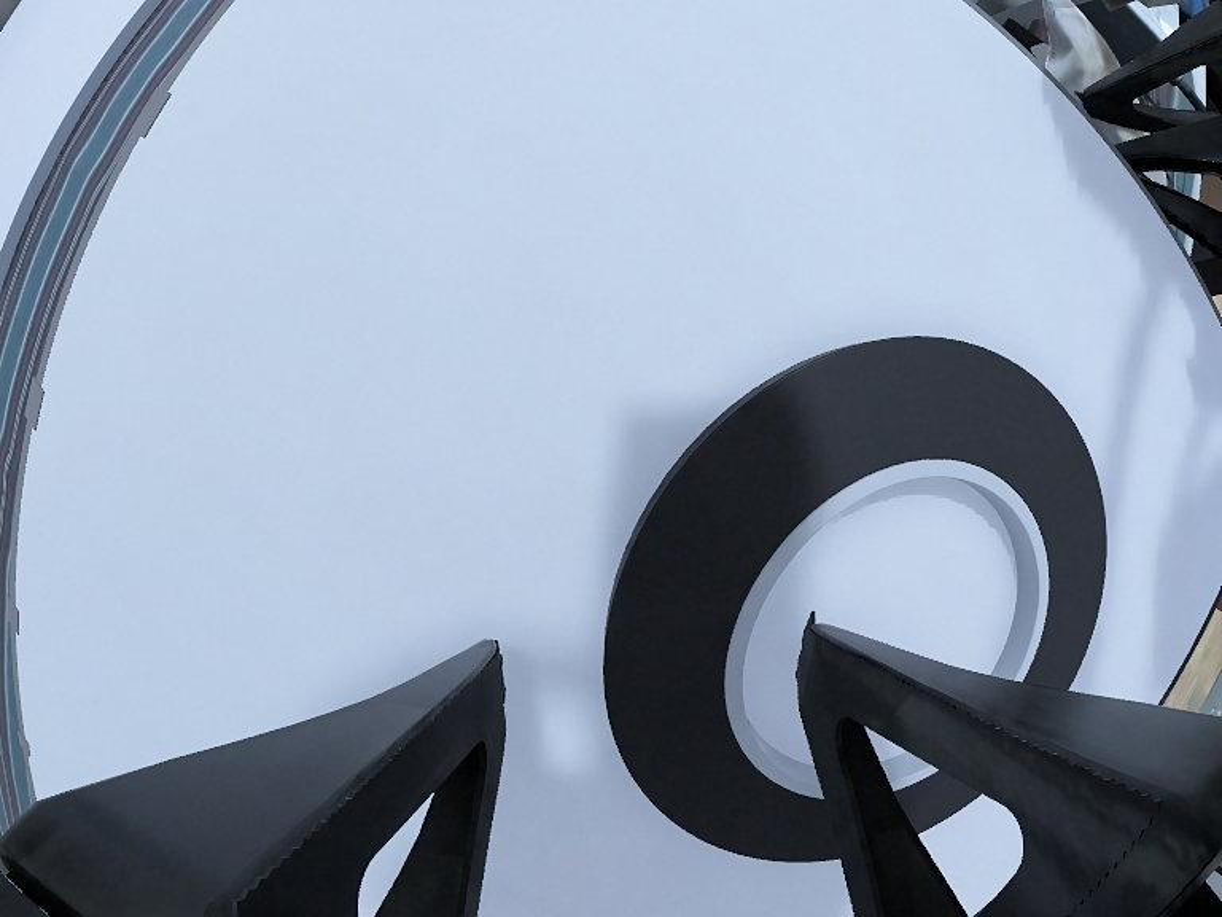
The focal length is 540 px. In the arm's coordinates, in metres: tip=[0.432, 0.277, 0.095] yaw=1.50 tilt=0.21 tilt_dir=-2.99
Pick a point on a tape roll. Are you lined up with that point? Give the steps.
Tape roll: at (899, 390)
Where the gripper would land: (655, 656)
Error right in the picture ~ 0.043 m
Error up in the picture ~ 0.047 m
Picture right, in the arm's axes = (cos(yaw), sin(yaw)) = (cos(1.50), sin(1.50)) = (0.071, 0.997)
Picture up, in the arm's axes = (-sin(yaw), cos(yaw)) = (-0.997, 0.071)
Move = error right * picture right + error up * picture up = 0.043 * (0.071, 0.997) + 0.047 * (-0.997, 0.071) = (-0.044, 0.046) m
New position = tip + move = (0.432, 0.277) + (-0.044, 0.046) = (0.388, 0.323) m
Distance to move = sqrt((-0.044)**2 + 0.046**2) = 0.064 m
Lined up (within 0.02 m)? 0.064 >= 0.02, so no
